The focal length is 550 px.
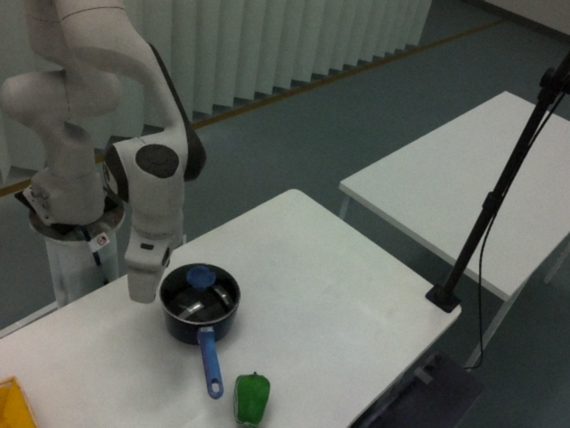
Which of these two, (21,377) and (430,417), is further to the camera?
(430,417)

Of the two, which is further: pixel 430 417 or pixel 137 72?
pixel 430 417

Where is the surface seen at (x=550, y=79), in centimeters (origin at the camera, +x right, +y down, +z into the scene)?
(48.7, -24.5, 100.4)

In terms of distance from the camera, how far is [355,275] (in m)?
1.427

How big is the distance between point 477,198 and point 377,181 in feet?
1.099

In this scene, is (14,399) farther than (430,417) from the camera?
No

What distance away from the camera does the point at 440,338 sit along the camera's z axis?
2.292m

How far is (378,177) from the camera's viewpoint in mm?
1785

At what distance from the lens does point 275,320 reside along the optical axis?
127.1cm

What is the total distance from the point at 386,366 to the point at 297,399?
0.738 ft

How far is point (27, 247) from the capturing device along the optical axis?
7.605 feet

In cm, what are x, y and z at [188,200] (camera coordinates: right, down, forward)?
(-47.9, -6.8, 271.7)

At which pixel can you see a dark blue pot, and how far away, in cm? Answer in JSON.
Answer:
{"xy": [178, 330], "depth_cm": 115.1}

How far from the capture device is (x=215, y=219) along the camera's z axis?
2638mm

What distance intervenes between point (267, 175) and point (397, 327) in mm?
1774

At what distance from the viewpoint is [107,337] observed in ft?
3.825

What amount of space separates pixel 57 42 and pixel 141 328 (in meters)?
0.619

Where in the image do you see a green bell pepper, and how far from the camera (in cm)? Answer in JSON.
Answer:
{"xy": [246, 401], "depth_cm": 103.6}

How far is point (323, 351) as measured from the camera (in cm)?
122.5
